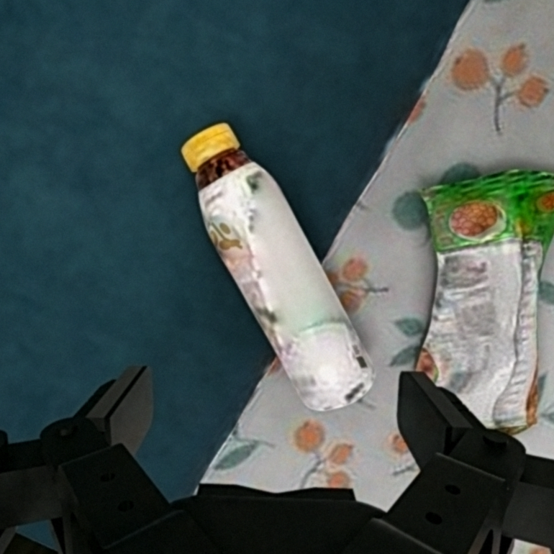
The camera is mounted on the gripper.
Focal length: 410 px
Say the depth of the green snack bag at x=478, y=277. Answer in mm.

317 millimetres.

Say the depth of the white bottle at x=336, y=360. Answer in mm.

290 millimetres.

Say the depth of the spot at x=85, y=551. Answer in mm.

78 millimetres.

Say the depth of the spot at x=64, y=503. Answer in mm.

78 millimetres.

